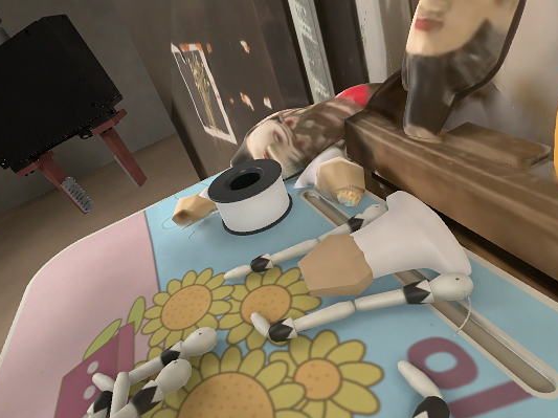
In the real world, how wide is the spool (inches)? Round it.
Answer: 3
Depth of the spool from the viewer (inches)? Round it.
Answer: 14
